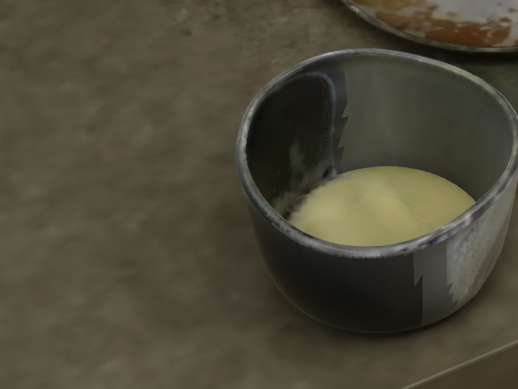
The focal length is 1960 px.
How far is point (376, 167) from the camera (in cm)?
165.8
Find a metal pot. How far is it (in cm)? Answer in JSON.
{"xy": [351, 230], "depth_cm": 161.0}
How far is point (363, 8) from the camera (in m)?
1.809
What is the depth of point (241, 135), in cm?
152.1
